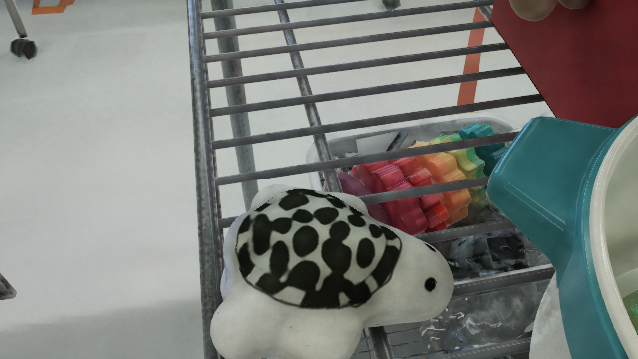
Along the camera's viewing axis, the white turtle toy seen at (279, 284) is 129 millimetres out.
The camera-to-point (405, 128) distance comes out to 881 millimetres.
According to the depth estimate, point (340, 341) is 127 millimetres from the camera.
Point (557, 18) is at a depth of 187 millimetres.
